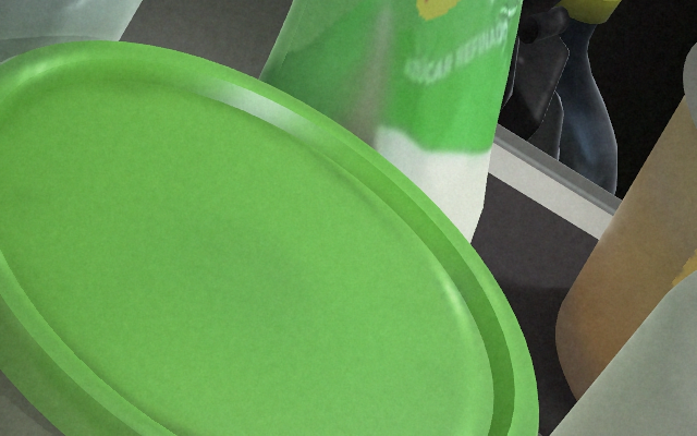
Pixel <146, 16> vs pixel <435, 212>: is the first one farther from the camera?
yep
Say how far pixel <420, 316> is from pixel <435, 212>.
3.6 centimetres
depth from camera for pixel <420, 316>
55.9 centimetres
